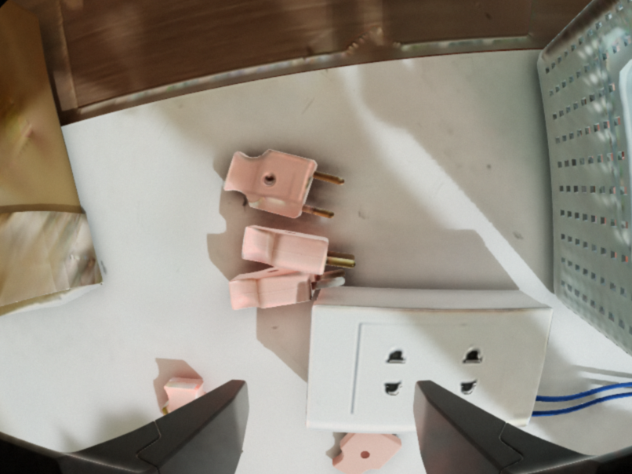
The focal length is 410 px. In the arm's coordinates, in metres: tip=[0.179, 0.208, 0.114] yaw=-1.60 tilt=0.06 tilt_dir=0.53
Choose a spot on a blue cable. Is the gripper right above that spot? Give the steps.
Blue cable: at (543, 412)
Spot straight below the gripper: (338, 314)
Error right in the picture ≈ 0.120 m
Error up in the picture ≈ -0.071 m
Picture right, in the arm's axes = (cos(yaw), sin(yaw)) = (cos(-1.60), sin(-1.60)) = (-0.029, -1.000)
Picture up, in the arm's axes = (-sin(yaw), cos(yaw)) = (1.000, -0.029)
Move = error right × picture right + error up × picture up = 0.120 × (-0.029, -1.000) + (-0.071) × (1.000, -0.029) = (-0.074, -0.118) m
Goal = tip + move = (0.179, 0.208) + (-0.074, -0.118) = (0.105, 0.090) m
Length of the move = √((-0.074)² + (-0.118)²) = 0.139 m
Lined up (within 0.02 m)? 0.139 ≥ 0.02, so no
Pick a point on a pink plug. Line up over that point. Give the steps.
Pink plug: at (290, 244)
Spot straight below the gripper: (338, 314)
Error right in the picture ≈ -0.023 m
Error up in the picture ≈ 0.031 m
Picture right, in the arm's axes = (cos(yaw), sin(yaw)) = (cos(-1.60), sin(-1.60)) = (-0.029, -1.000)
Picture up, in the arm's axes = (-sin(yaw), cos(yaw)) = (1.000, -0.029)
Move = error right × picture right + error up × picture up = -0.023 × (-0.029, -1.000) + 0.031 × (1.000, -0.029) = (0.032, 0.022) m
Goal = tip + move = (0.179, 0.208) + (0.032, 0.022) = (0.211, 0.230) m
Length of the move = √(0.032² + 0.022²) = 0.039 m
Lined up before moving (within 0.02 m)? 0.039 ≥ 0.02, so no
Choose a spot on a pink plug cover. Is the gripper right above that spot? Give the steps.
Pink plug cover: at (349, 461)
Spot straight below the gripper: (338, 314)
Error right in the picture ≈ 0.007 m
Error up in the picture ≈ -0.112 m
Picture right, in the arm's axes = (cos(yaw), sin(yaw)) = (cos(-1.60), sin(-1.60)) = (-0.029, -1.000)
Picture up, in the arm's axes = (-sin(yaw), cos(yaw)) = (1.000, -0.029)
Move = error right × picture right + error up × picture up = 0.007 × (-0.029, -1.000) + (-0.112) × (1.000, -0.029) = (-0.112, -0.004) m
Goal = tip + move = (0.179, 0.208) + (-0.112, -0.004) = (0.067, 0.204) m
Length of the move = √((-0.112)² + (-0.004)²) = 0.112 m
Lined up (within 0.02 m)? 0.112 ≥ 0.02, so no
